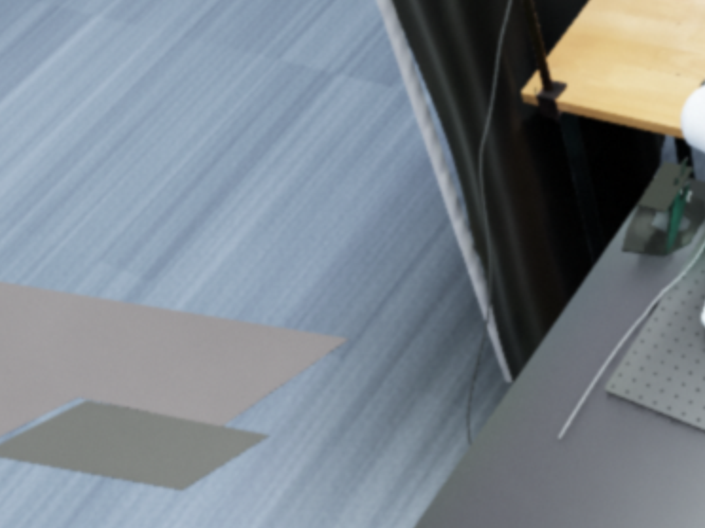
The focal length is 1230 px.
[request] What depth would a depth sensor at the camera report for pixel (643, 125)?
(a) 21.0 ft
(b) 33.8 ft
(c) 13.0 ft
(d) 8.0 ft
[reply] (d) 8.0 ft
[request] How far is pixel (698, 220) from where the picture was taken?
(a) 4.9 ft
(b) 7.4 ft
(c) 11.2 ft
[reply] (b) 7.4 ft
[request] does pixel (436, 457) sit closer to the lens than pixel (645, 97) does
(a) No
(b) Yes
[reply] (a) No
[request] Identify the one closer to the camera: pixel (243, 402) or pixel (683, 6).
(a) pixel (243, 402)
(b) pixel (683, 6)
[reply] (b) pixel (683, 6)
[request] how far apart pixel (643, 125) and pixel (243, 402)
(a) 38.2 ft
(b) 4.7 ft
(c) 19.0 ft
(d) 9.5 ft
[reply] (b) 4.7 ft
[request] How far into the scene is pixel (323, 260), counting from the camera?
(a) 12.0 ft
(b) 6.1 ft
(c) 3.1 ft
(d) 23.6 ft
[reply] (a) 12.0 ft
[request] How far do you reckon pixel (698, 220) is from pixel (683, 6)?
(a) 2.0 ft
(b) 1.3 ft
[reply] (a) 2.0 ft
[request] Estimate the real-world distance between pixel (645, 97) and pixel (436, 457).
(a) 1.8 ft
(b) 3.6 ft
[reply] (b) 3.6 ft
